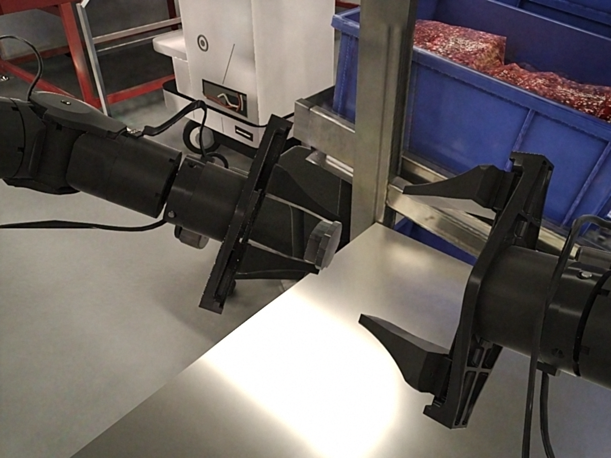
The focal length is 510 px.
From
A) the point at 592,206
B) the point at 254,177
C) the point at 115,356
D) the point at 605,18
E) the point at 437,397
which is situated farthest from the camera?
the point at 115,356

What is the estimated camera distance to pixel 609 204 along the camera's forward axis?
2.282 feet

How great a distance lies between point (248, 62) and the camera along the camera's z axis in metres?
2.029

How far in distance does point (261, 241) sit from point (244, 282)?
19.14 inches

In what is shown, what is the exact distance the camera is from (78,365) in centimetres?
159.2

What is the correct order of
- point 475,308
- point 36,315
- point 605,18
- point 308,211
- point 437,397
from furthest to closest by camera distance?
1. point 36,315
2. point 605,18
3. point 308,211
4. point 437,397
5. point 475,308

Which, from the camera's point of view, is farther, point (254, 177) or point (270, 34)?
point (270, 34)

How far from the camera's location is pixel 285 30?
2.042 metres

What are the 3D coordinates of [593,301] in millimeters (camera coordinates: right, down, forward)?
(140, 35, 249)

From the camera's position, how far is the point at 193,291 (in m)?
1.857

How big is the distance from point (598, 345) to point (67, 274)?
1.996 m

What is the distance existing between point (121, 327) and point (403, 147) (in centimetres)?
125.9

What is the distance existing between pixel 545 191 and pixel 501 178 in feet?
0.089

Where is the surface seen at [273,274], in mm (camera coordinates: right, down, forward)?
(-108, 155, 1744)

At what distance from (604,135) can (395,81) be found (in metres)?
0.262

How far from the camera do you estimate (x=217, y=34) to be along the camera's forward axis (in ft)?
6.823

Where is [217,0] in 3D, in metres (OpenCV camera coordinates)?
(-0.342, -0.887, 1.991)

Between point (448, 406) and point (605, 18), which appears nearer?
point (448, 406)

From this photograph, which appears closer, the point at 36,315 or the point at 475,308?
the point at 475,308

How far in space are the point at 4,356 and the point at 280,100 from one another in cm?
139.2

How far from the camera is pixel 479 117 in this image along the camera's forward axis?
731mm

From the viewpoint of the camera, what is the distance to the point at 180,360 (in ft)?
5.262

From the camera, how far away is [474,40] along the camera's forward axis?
86.1 centimetres
